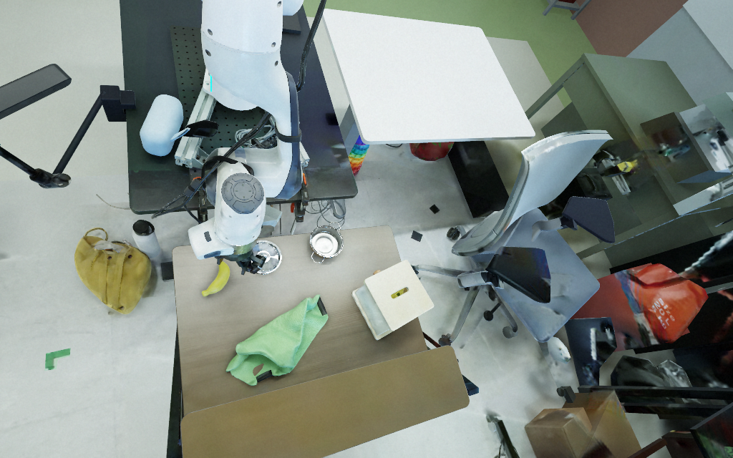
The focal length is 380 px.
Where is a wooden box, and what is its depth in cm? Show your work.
Location: (376, 315)
Opposite edges: (362, 314), (419, 280)
Size in pixels = √((419 - 362)² + (314 - 280)²) = 66 px
Real size ≈ 18.4 cm
Depth = focal length × real size / size in pixels = 380 × 18.4 / 66 = 105.9 cm
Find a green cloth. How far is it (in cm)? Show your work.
Location: (268, 343)
Opposite edges: (234, 377), (327, 315)
Size in pixels = √((327 - 234)² + (377 - 315)²) = 112 px
Real size ≈ 26.7 cm
Depth = focal length × real size / size in pixels = 380 × 26.7 / 112 = 90.6 cm
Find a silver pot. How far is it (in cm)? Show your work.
Location: (322, 240)
Opposite edges: (310, 247), (342, 236)
Size in pixels = √((342 - 310)² + (247 - 236)²) = 34 px
Real size ≈ 10.0 cm
Depth = focal length × real size / size in pixels = 380 × 10.0 / 34 = 111.8 cm
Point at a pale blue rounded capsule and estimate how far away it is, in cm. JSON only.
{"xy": [153, 132], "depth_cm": 92.0}
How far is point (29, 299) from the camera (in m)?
1.395
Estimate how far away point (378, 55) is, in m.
1.512
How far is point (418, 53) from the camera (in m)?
1.604
